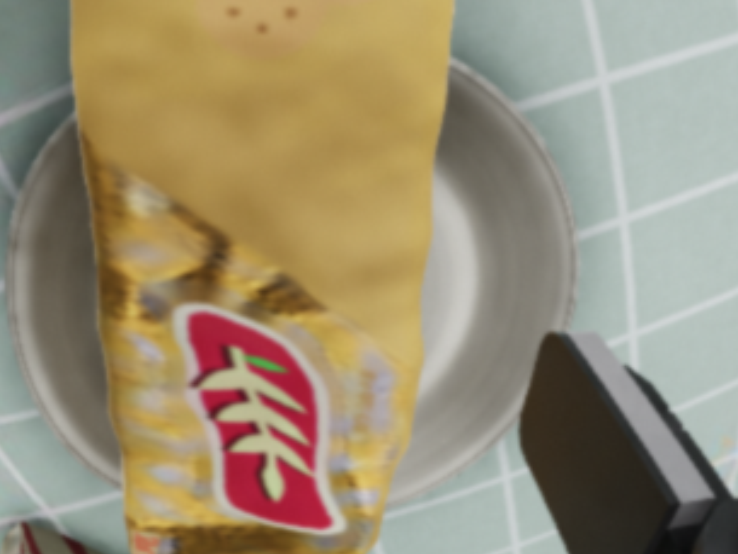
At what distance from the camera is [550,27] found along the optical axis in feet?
0.514

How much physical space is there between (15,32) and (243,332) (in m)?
0.085

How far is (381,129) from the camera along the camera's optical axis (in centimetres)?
10.4

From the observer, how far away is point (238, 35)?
0.301ft

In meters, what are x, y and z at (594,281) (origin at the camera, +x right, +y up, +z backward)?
(0.063, -0.001, -0.193)

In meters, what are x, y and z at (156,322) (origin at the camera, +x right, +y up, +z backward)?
(-0.035, -0.008, -0.113)

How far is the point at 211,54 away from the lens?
9.3cm

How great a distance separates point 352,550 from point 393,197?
3.36 inches

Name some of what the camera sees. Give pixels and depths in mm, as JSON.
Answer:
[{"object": "yellow biscuit packet", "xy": [257, 168], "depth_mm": 103}]

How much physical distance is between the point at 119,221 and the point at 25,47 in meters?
0.064

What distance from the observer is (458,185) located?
16.8 cm

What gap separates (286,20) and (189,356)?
58 millimetres

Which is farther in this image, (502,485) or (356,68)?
(502,485)

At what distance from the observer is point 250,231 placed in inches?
4.25

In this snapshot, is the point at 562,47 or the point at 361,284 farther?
the point at 562,47

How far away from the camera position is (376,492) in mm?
142

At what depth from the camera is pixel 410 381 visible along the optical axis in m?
0.127
